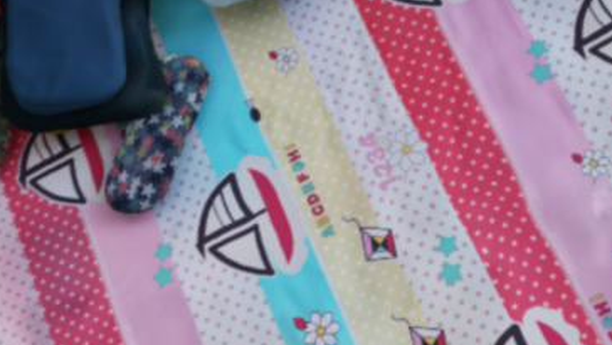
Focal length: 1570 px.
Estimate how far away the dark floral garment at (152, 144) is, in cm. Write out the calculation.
Real size: about 25.1 cm
Endpoints: (125, 213), (188, 55)
Size in the image = sqrt((188 - 125)^2 + (213 - 55)^2) = 170 px
Distance from the camera = focal length * real size / size in the image = 1570 * 25.1 / 170 = 231.8 cm
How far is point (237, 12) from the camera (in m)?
2.35
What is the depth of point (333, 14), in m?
2.28
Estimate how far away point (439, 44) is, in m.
2.19
